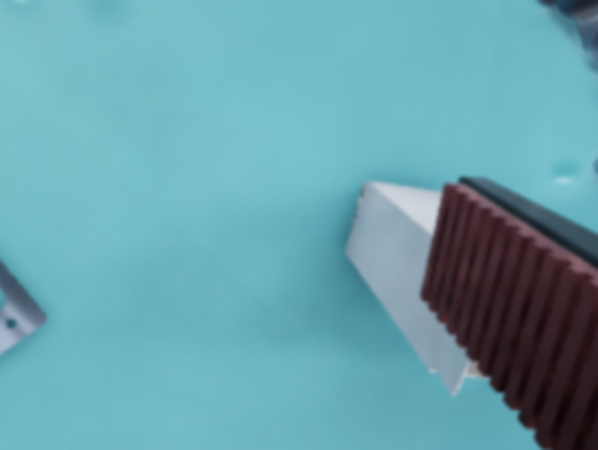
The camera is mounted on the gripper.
From where the picture was taken, pixel (47, 32) is about 251 mm away.
Behind pixel (450, 307), at a greater camera distance, sits pixel (211, 404), by 205 mm.
Pixel (122, 420) lies at roughly 307 mm from the camera.
In this image, the depth of pixel (479, 160) is roughly 298 mm.
